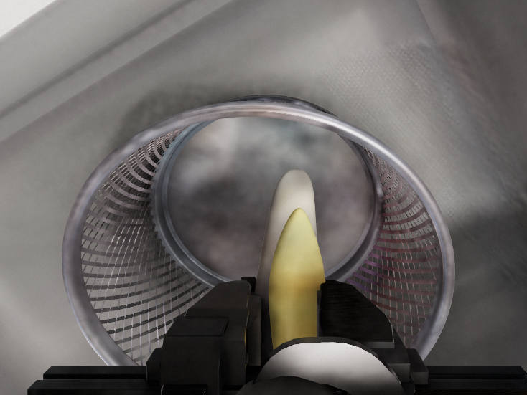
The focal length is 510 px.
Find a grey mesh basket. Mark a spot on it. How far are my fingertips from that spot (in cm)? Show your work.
Where the fingertips would meet: pixel (289, 320), depth ≈ 14.7 cm
Grey mesh basket: pixel (238, 147), depth ≈ 17.8 cm
Ahead = object depth - fingertip depth = 17.8 - 14.7 = 3.1 cm
Right of the fingertips ≈ -1.8 cm
Down from the fingertips ≈ -5.1 cm
Distance = √(ahead² + right² + down²) = √(3.1² + (-1.8)² + (-5.1)²) = 6.2 cm
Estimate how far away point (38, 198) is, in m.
0.19
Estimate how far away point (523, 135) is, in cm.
14.5
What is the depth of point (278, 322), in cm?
13.3
